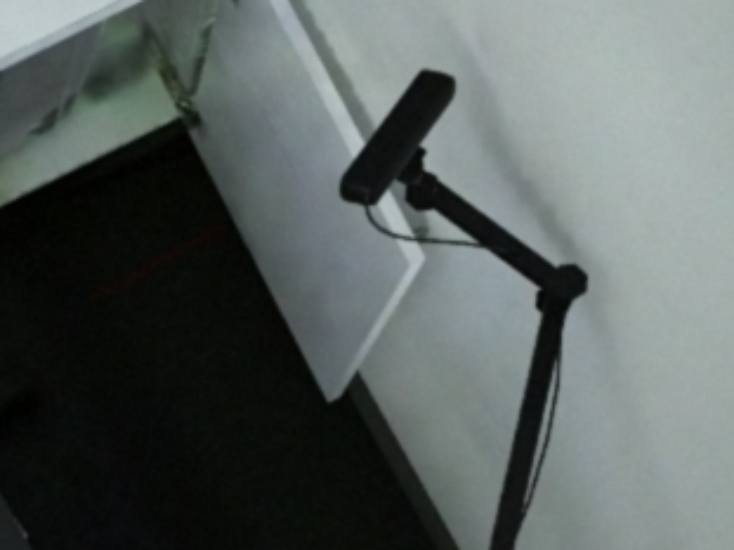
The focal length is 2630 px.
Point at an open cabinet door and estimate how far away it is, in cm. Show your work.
Location: (267, 159)
Opposite edges: (214, 17), (379, 334)
Span in the image = sqrt((379 - 214)^2 + (334 - 17)^2) = 357 px
True span ≈ 42.8 cm
Distance = focal length * true span / span in the image = 2630 * 42.8 / 357 = 315.3 cm
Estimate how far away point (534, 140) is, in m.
2.428
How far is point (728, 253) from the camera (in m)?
2.126
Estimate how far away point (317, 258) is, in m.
3.197
